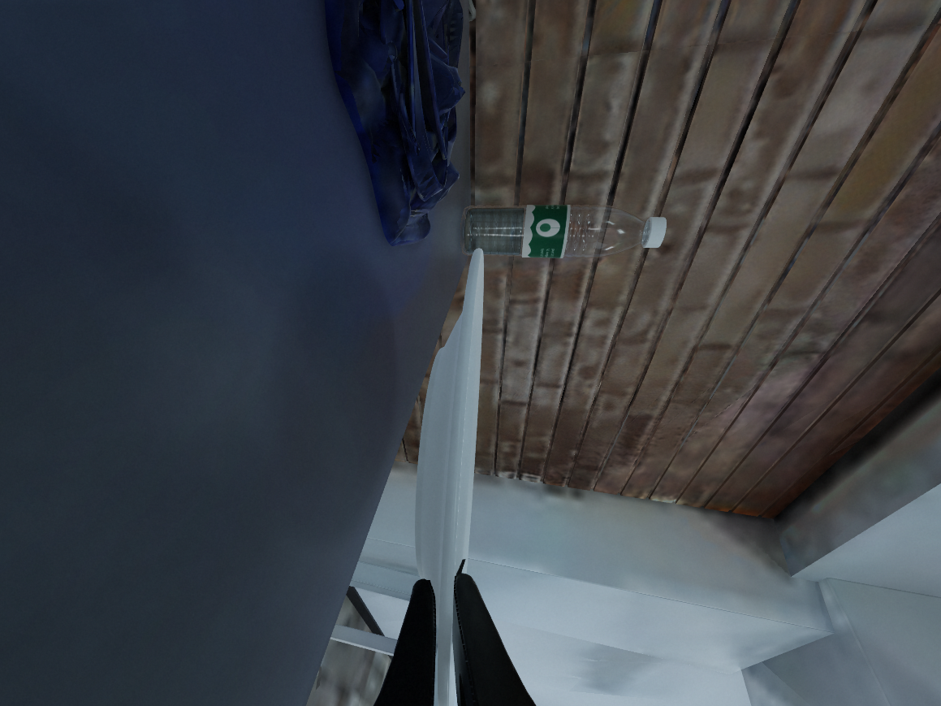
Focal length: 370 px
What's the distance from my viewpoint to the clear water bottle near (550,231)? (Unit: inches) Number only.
17.6
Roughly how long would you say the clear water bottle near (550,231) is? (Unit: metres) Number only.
0.223
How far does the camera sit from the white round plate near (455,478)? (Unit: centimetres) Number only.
7.1
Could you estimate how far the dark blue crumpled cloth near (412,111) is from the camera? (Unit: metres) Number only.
0.188
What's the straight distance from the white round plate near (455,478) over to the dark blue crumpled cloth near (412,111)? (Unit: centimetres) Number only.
19.6
